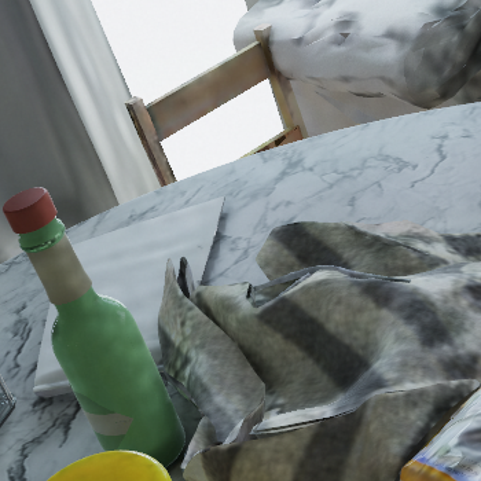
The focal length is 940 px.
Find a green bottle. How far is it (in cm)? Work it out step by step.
Location: (92, 319)
Opposite edges: (60, 366), (138, 327)
Size in the image = √((138 − 60)² + (366 − 327)²) = 87 px
Real size ≈ 4.9 cm
Distance from the camera = focal length × real size ÷ size in the image = 940 × 4.9 ÷ 87 = 52.9 cm
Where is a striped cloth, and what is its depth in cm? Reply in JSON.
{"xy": [315, 327], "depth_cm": 52.9}
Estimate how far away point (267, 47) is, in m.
1.562
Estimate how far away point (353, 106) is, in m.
1.741
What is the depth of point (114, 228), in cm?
84.4
